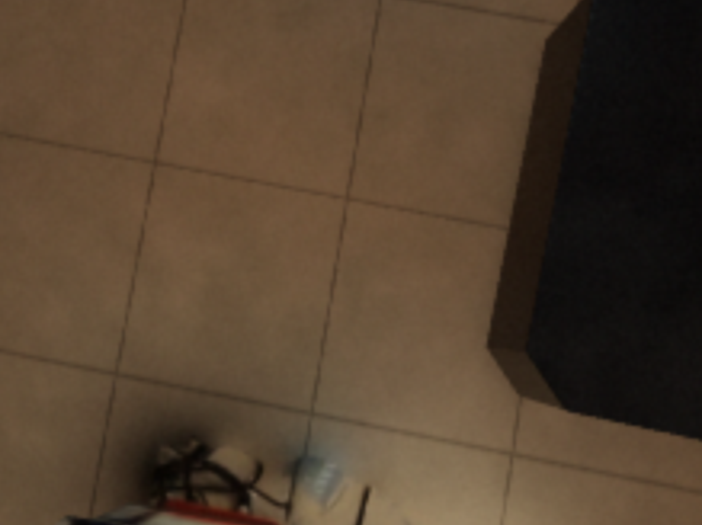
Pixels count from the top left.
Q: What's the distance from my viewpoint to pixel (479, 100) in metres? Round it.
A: 1.3 m
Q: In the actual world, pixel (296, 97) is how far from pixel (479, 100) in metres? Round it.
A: 0.3 m
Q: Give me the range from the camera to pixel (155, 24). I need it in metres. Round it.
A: 1.3 m
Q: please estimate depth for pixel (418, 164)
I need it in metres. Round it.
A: 1.3 m
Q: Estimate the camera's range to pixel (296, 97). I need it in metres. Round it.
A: 1.3 m
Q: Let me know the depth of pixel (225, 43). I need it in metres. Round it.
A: 1.3 m
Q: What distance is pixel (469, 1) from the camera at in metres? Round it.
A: 1.3 m
